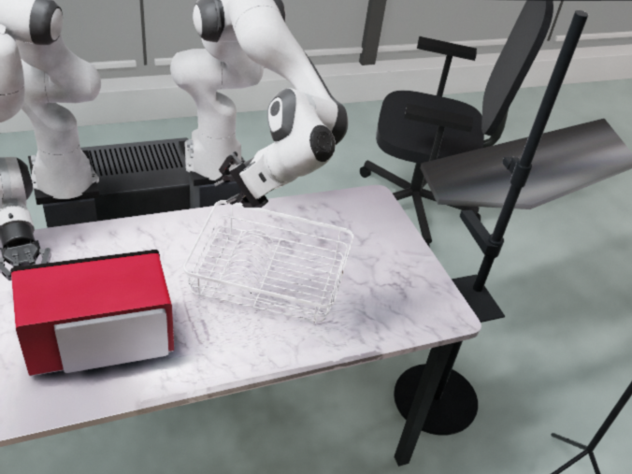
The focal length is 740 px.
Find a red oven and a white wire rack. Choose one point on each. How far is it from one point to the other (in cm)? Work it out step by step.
Red oven: pixel (107, 313), depth ≈ 160.9 cm
White wire rack: pixel (342, 229), depth ≈ 204.7 cm
Offset across the image ≈ 55.4 cm
Depth offset = 204.7 − 160.9 = 43.8 cm
Straight-line distance = √(offset across the image² + depth offset²) = √(55.4² + 43.8²) = 70.6 cm
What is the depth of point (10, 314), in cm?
180.2
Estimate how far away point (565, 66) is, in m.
1.77
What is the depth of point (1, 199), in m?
1.80
